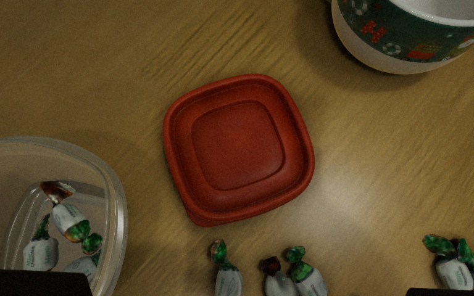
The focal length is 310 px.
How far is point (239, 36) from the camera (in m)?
0.285
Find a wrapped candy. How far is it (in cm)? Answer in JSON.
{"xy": [447, 273], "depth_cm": 22.1}
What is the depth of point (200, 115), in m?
0.255
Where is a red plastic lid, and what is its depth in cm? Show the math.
Pixel: (220, 168)
Endpoints: (169, 170), (305, 125)
Size in pixels = sqrt((305 - 169)^2 + (170 - 125)^2) = 143 px
Real size ≈ 11.1 cm
Depth = focal length * real size / size in pixels = 310 * 11.1 / 143 = 24.1 cm
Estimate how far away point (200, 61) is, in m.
0.278
